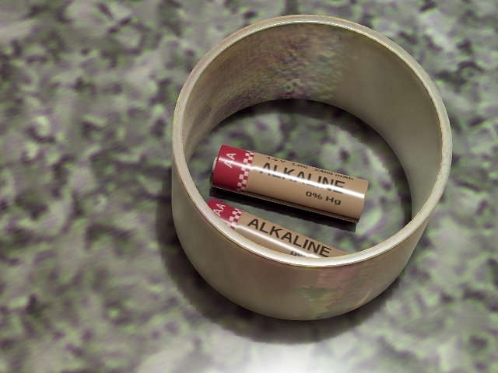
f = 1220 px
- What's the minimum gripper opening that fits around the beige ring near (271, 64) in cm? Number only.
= 8
